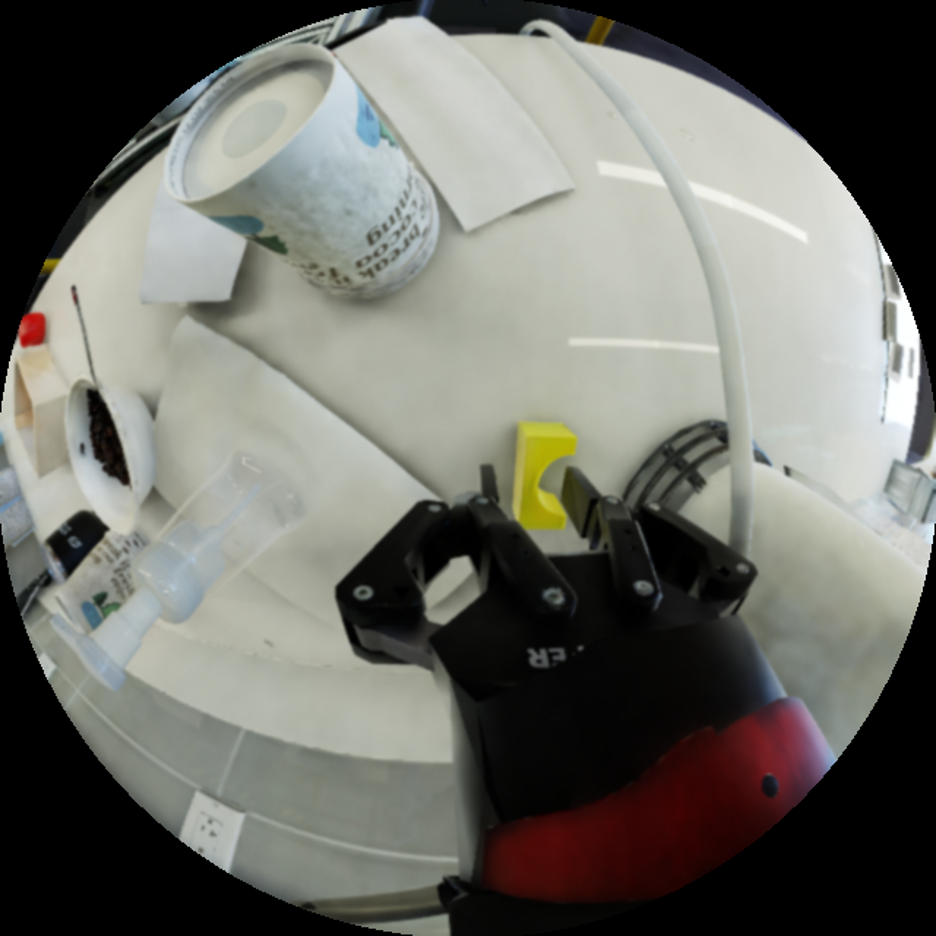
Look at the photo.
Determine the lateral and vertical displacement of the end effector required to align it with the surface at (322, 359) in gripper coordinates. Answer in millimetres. It's 126 millimetres left and 68 millimetres up.
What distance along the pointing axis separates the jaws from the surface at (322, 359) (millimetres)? 46 millimetres more.
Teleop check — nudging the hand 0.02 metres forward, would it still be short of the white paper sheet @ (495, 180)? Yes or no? Yes.
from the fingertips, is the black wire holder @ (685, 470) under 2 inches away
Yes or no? No.
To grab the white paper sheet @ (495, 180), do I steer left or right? Going by the photo, left.
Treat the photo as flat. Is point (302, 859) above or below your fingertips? Point (302, 859) appears below the fingertips in the photo.
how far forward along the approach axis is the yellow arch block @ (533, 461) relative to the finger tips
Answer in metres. 0.013 metres more.
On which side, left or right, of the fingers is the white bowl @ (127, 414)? Easy: left.
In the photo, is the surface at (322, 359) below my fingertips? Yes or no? No.
